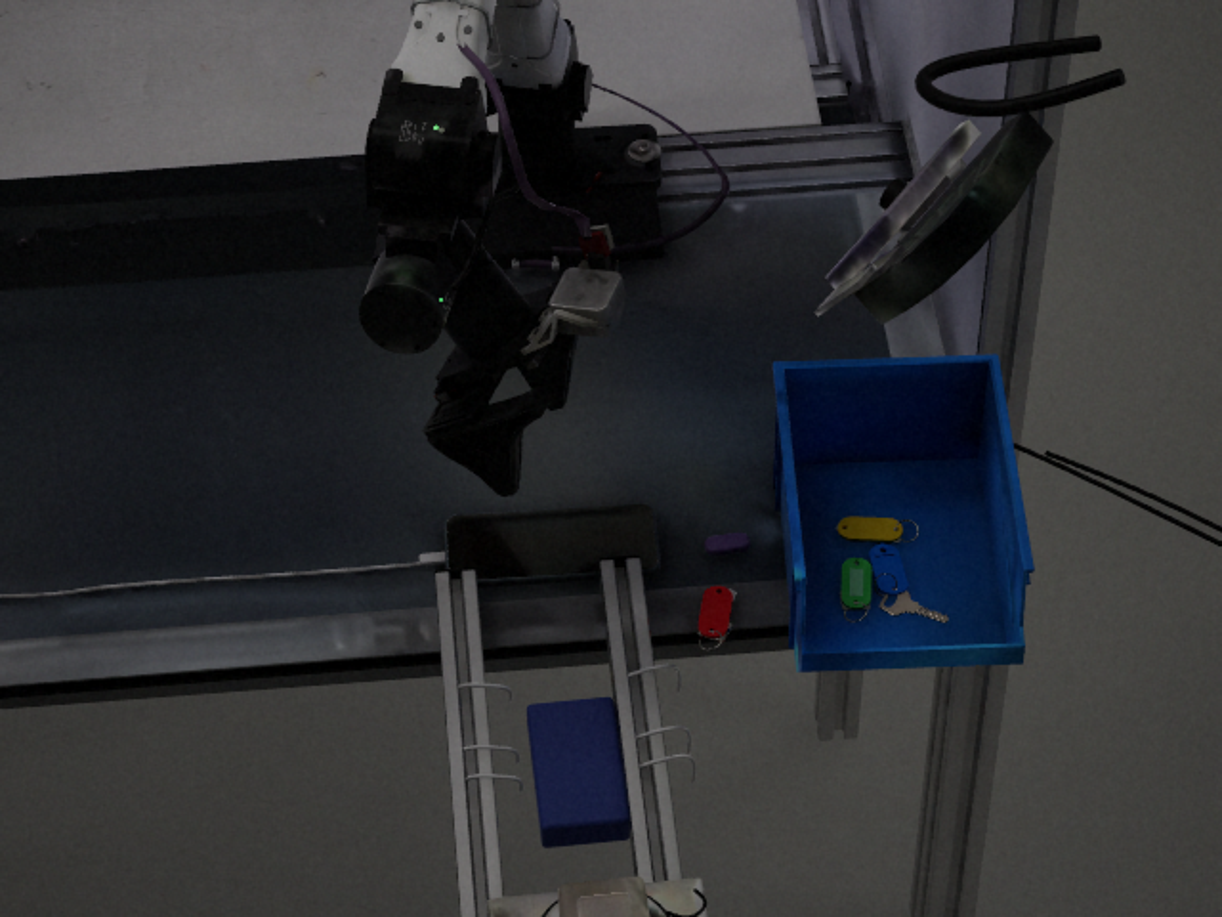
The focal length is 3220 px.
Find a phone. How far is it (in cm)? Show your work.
Location: (627, 532)
Endpoints: (445, 552), (658, 539)
Size in the image = √((658 - 445)² + (552 - 539)²) = 213 px
Real size ≈ 15.8 cm
Distance = focal length · real size / size in the image = 3220 · 15.8 / 213 = 238.9 cm
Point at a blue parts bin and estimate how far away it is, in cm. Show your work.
Location: (944, 446)
Endpoints: (781, 517), (1025, 508)
Size in the image = √((1025 - 781)² + (517 - 508)²) = 244 px
Real size ≈ 18.3 cm
Distance = focal length · real size / size in the image = 3220 · 18.3 / 244 = 241.5 cm
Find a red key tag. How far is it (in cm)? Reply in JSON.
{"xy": [713, 608], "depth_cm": 234.7}
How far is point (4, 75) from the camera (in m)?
2.764
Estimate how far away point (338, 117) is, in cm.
272.2
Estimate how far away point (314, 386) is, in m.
2.508
